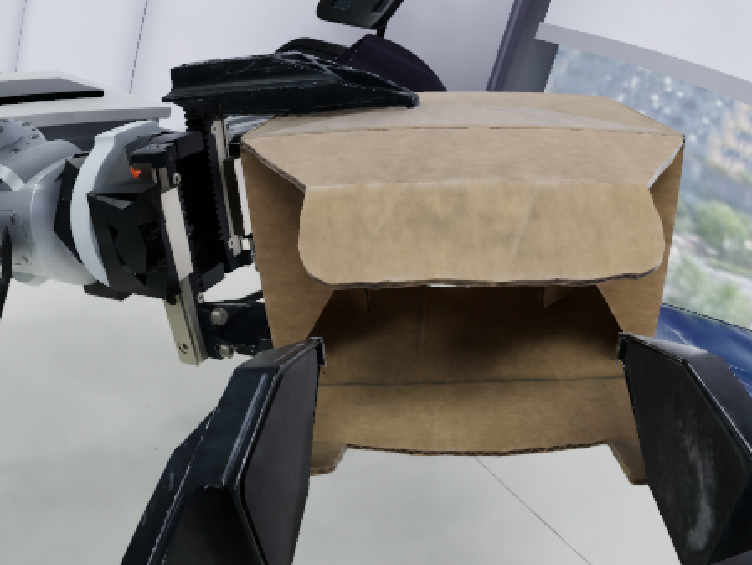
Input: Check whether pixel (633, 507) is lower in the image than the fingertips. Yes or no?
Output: yes
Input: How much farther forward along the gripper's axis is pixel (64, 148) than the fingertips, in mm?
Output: about 112 millimeters
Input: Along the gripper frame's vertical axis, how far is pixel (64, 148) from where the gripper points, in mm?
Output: up: 30 millimeters
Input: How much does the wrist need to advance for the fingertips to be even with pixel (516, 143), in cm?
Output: about 1.1 centimeters
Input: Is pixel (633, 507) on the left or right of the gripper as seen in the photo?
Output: right
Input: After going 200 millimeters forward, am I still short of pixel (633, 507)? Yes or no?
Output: no
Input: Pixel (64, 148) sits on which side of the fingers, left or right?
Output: left
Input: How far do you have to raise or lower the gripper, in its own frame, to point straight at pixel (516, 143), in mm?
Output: up: 40 millimeters
